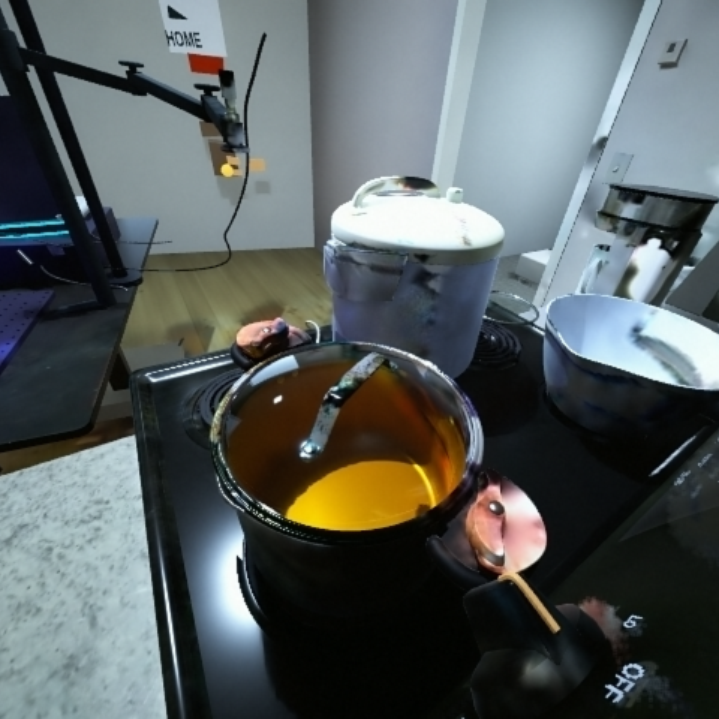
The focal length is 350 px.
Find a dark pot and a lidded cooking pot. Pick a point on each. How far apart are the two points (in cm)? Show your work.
Dark pot: pixel (328, 587), depth ≈ 25.1 cm
Lidded cooking pot: pixel (453, 286), depth ≈ 44.0 cm
Offset across the image ≈ 28.9 cm
Depth offset = 44.0 - 25.1 = 18.9 cm
Distance = √(offset across the image² + depth offset²) = √(28.9² + 18.9²) = 34.5 cm
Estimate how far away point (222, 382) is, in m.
0.53
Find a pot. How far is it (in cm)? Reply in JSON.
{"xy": [634, 390], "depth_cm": 40.9}
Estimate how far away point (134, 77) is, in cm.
61.3
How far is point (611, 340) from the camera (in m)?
0.60
